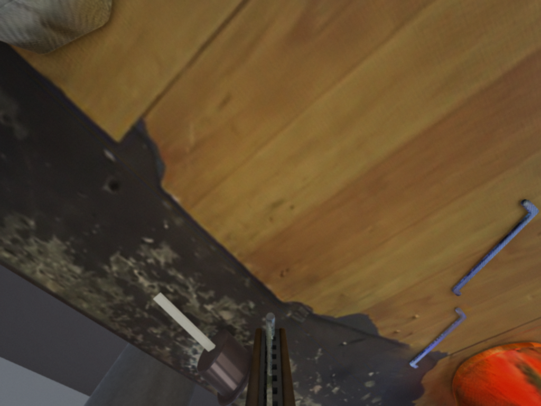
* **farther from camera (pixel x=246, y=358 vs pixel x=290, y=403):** Pixel x=246, y=358
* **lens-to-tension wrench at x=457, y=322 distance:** 14 centimetres
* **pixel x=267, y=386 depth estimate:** 9 centimetres
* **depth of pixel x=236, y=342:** 13 centimetres
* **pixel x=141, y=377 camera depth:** 30 centimetres
